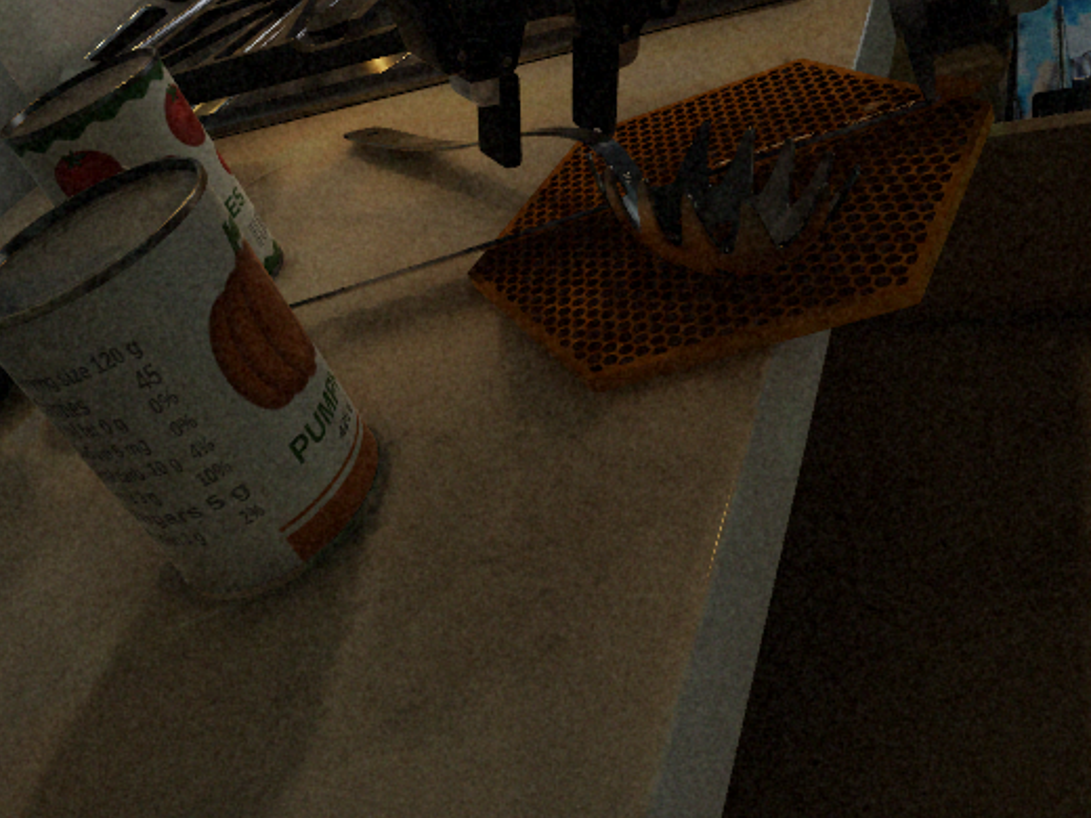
Operator: Is the large white can seen at (227, 405) or is the silver pasta server seen at (768, 214) the farther one from the camera? Tell me briefly.
Robot: The silver pasta server lies farther out.
Operator: Ignore everything else; how wide is the large white can seen at (227, 405)? Tell me briefly.
Robot: 3 in or so.
Operator: The large white can seen at (227, 405) length? Tell me briefly.
Robot: My estimate is 5 in.
